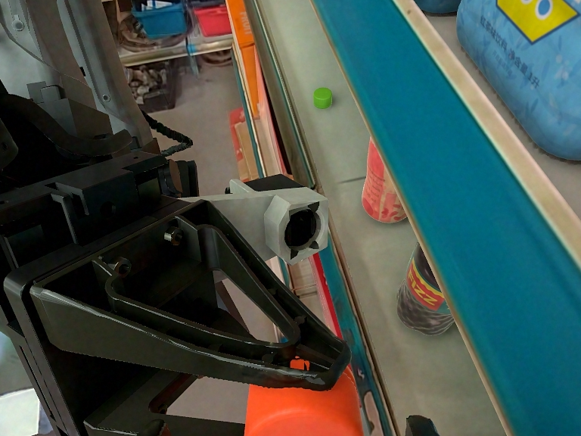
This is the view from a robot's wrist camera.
<question>Which one is deeper in the image, point (580, 34) or point (489, 42)?</question>
<answer>Point (489, 42)</answer>
<question>Point (355, 132) is how far from the camera?</question>
<answer>About 570 mm</answer>
<question>distance camera point (444, 303)</question>
<answer>About 317 mm</answer>
<question>From this vantage point, how far off is point (41, 222)?</question>
<answer>About 117 mm</answer>
<question>Is point (156, 226) less than 250 mm away from where the picture was taken? (yes/no)</question>
<answer>Yes</answer>
<question>What's the camera depth reading for point (91, 157)?</question>
<answer>About 213 mm</answer>
